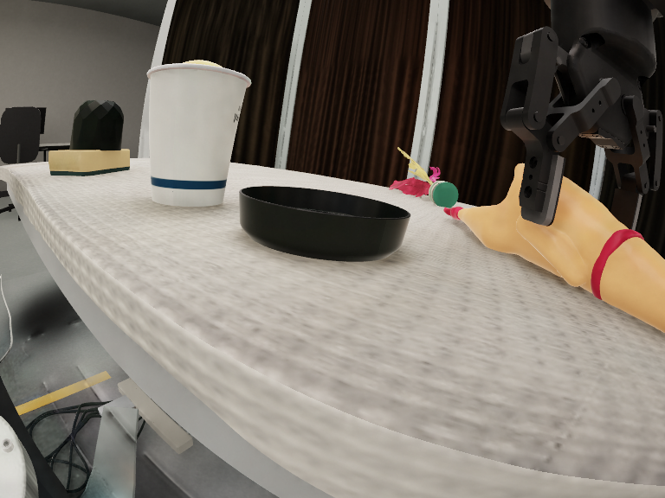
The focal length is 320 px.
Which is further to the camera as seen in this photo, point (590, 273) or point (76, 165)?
point (76, 165)

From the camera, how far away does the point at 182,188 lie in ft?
0.582

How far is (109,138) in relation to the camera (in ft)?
1.021

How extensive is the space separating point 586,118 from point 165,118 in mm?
234

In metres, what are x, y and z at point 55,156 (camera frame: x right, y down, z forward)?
(-0.334, -0.111, 0.268)

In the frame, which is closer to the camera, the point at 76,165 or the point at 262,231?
the point at 262,231

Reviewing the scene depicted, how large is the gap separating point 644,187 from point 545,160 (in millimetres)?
103

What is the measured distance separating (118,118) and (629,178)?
52.3 cm

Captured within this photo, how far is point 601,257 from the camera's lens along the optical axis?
118 mm

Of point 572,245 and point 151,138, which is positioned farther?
point 151,138

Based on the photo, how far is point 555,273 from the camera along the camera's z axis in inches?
6.24

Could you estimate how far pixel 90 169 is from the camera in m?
0.291

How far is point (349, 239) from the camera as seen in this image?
0.381 ft

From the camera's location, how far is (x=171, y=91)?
15.3 centimetres

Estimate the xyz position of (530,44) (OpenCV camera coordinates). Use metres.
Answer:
(0.101, -0.105, 0.116)

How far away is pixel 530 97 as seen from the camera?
0.117m

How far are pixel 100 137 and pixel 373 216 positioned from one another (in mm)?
351
